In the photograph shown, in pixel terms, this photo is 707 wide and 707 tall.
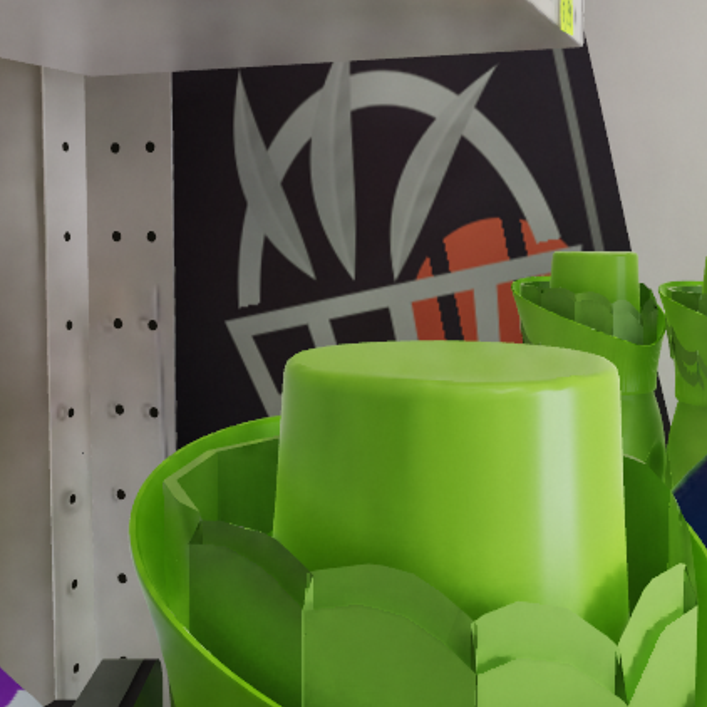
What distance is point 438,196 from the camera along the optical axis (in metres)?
0.600

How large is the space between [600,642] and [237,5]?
0.361m

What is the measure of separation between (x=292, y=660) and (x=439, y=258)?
1.692 ft

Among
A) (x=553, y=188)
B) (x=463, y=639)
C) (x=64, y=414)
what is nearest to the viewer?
(x=463, y=639)

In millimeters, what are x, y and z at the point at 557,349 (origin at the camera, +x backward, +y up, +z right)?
(-122, 1, 24)

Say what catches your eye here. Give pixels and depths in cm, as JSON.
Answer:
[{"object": "green softener bottle", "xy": [637, 324], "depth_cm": 43.3}]

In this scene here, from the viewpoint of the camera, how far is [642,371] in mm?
435

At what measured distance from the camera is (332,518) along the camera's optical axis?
0.102 meters

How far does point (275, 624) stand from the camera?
0.096 meters

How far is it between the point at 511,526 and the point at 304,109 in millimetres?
545

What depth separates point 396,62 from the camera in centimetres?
60.2

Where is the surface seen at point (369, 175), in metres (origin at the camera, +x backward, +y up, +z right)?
(-0.609, 0.104, 0.009)

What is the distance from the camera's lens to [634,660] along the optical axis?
101mm

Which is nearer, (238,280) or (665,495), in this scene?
(665,495)

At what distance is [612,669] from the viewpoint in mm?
98

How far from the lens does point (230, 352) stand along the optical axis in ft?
2.086

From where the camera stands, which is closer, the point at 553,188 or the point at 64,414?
the point at 553,188

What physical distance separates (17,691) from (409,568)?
0.913 ft
